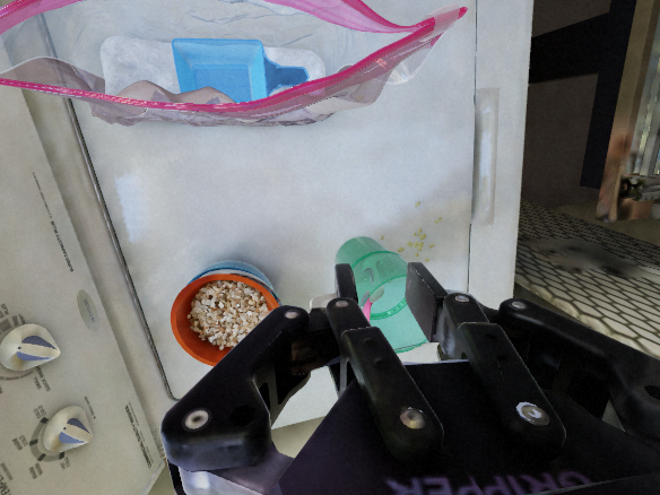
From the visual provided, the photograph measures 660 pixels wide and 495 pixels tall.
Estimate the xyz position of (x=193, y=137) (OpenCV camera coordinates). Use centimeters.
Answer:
(-14.3, -11.6, 36.8)

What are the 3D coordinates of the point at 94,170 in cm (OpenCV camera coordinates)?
(-24.7, -8.1, 36.5)

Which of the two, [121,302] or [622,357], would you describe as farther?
[121,302]

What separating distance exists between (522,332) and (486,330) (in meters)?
0.029

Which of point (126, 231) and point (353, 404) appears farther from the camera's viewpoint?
point (126, 231)

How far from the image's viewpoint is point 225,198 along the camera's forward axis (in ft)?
1.288

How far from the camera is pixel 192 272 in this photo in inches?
16.29

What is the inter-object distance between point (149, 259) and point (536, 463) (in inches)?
16.37

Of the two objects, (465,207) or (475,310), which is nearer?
(475,310)

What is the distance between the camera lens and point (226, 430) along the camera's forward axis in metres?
0.075

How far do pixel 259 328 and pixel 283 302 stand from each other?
0.343m

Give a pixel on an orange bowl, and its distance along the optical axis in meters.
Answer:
(188, 341), 0.370 meters

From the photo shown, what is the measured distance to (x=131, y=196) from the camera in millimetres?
377

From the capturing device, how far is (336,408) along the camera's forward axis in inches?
3.35

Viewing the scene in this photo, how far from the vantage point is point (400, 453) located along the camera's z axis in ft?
0.226

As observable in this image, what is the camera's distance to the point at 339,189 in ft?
1.367

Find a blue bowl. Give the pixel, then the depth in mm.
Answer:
[239, 267], 380 mm

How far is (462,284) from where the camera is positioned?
510 mm

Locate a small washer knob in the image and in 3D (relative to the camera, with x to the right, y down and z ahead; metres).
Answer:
(81, 431), at (-0.240, 0.178, 0.336)

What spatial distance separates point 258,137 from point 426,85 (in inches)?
8.02
